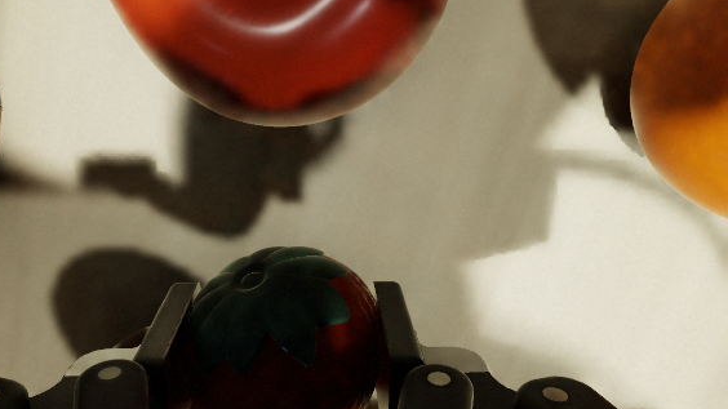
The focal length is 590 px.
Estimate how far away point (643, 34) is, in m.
0.17
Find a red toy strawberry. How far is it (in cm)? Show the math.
Location: (307, 369)
Opposite edges: (183, 339), (379, 339)
Apparent span = 379 - 183 = 196 px
Actual span ≈ 4.2 cm
Distance = focal length · actual span / apparent span = 590 · 4.2 / 196 = 12.6 cm
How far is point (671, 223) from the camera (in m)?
0.19
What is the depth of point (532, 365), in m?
0.20
